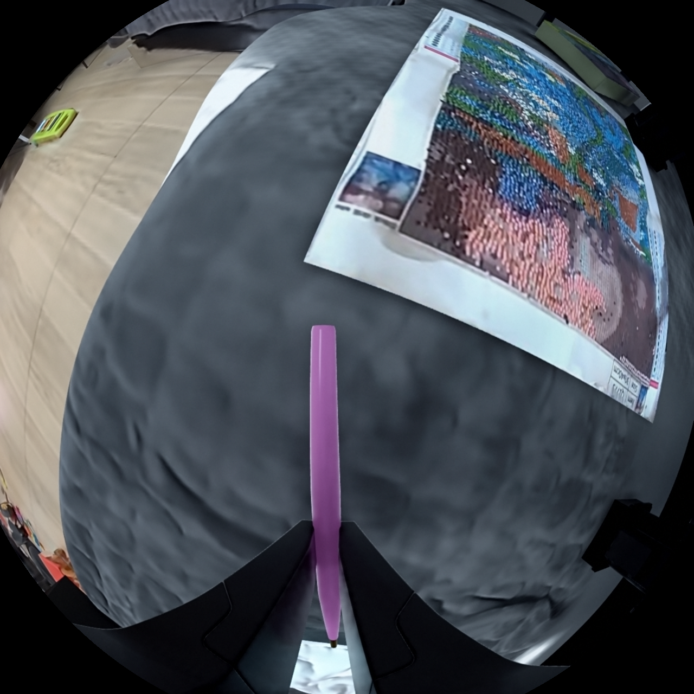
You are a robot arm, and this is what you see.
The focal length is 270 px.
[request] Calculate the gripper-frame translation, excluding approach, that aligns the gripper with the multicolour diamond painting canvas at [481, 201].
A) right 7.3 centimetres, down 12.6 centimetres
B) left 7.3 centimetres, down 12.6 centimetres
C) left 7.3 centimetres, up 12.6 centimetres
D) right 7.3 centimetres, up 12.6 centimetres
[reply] D) right 7.3 centimetres, up 12.6 centimetres
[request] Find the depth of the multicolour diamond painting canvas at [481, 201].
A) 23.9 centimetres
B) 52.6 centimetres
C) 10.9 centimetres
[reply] C) 10.9 centimetres
